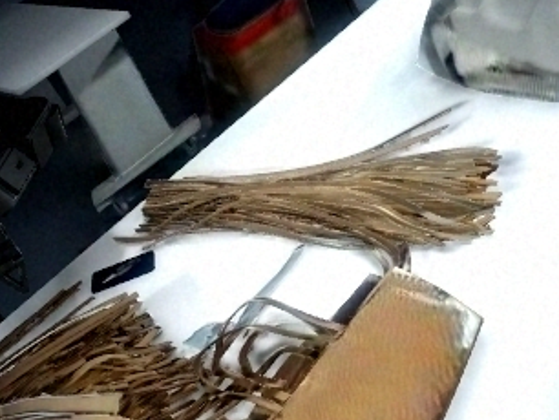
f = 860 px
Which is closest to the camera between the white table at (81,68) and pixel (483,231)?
Pixel (483,231).
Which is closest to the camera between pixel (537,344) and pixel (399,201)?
Pixel (537,344).
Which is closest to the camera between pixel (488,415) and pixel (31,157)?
Pixel (488,415).
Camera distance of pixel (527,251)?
Approximately 1.69 m.
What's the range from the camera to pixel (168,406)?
Approximately 1.71 m.
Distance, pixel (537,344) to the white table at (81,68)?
Approximately 2.56 m.
